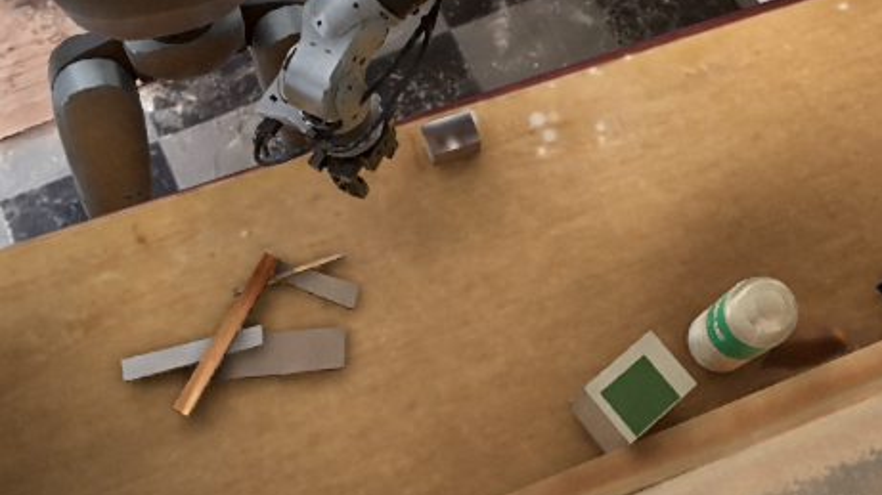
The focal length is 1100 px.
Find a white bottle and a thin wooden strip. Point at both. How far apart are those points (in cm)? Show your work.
White bottle: at (727, 344), depth ≈ 97.5 cm
Thin wooden strip: at (186, 398), depth ≈ 98.4 cm
Offset in the image plane ≈ 48.7 cm
Depth offset = 98.4 − 97.5 = 0.9 cm
Total distance = √(offset in the image plane² + depth offset²) = √(48.7² + 0.9²) = 48.7 cm
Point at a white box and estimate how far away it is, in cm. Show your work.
Position in the image: (613, 406)
Edges: (606, 367), (654, 422)
Size in pixels = √((654 − 606)² + (422 − 367)²) = 73 px
True size ≈ 6.1 cm
Depth = focal length × true size / size in pixels = 1100 × 6.1 / 73 = 91.9 cm
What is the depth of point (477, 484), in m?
1.011
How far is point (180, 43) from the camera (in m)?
1.204
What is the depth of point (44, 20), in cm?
198.6
